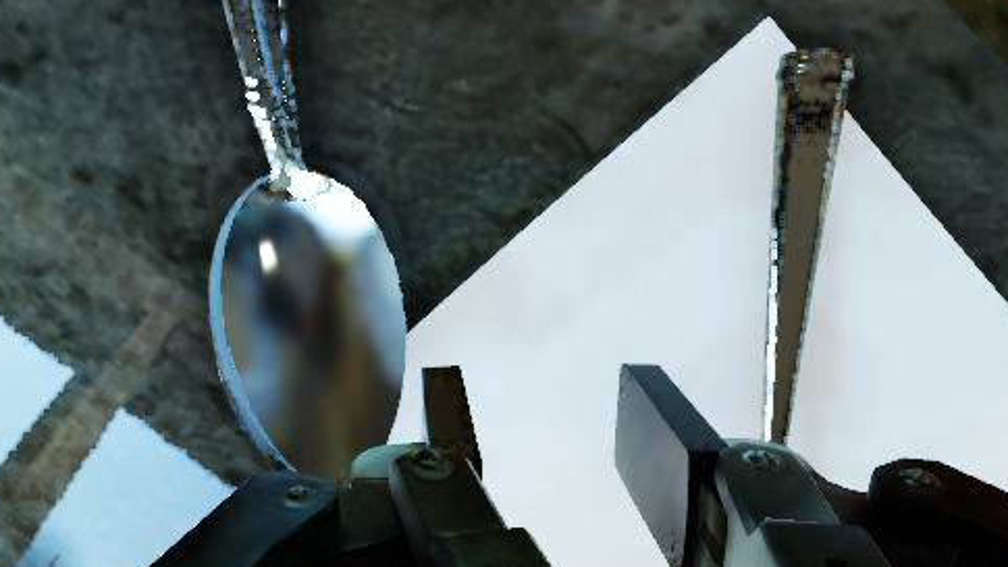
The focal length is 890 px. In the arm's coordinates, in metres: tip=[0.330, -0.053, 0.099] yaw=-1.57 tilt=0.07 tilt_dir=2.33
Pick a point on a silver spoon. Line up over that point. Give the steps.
Silver spoon: at (308, 327)
Spot straight below the gripper: (509, 314)
Gap right in the picture: about -0.047 m
Gap up in the picture: about 0.001 m
Picture right, in the arm's axes = (cos(yaw), sin(yaw)) = (cos(-1.57), sin(-1.57)) = (0.001, -1.000)
Picture up, in the arm's axes = (-sin(yaw), cos(yaw)) = (1.000, 0.001)
Move = gap right * picture right + gap up * picture up = -0.047 * (0.001, -1.000) + 0.001 * (1.000, 0.001) = (0.001, 0.047) m
New position = tip + move = (0.330, -0.053) + (0.001, 0.047) = (0.331, -0.006) m
Length of the move = sqrt(0.001^2 + 0.047^2) = 0.047 m
Lined up already (within 0.02 m)? 0.047 >= 0.02, so no
